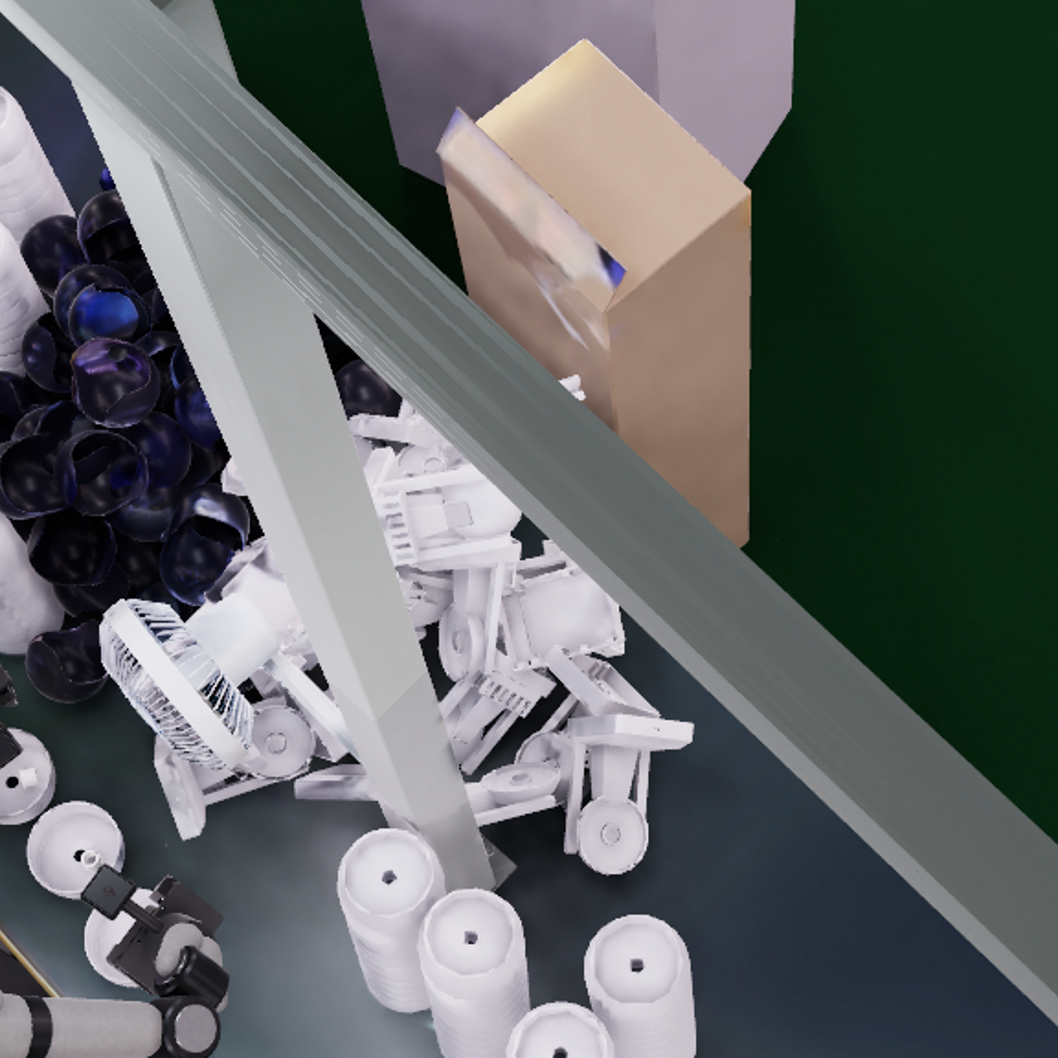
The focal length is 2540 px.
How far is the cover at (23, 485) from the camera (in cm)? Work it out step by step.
True size ~ 9.0 cm
Opposite edges: (11, 440), (32, 517)
Apparent size = sqrt((32 - 11)**2 + (517 - 440)**2) = 80 px
Depth = focal length * true size / apparent size = 2540 * 9.0 / 80 = 285.8 cm
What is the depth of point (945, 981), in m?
2.906
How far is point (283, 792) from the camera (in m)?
3.020
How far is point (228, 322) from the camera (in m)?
1.635
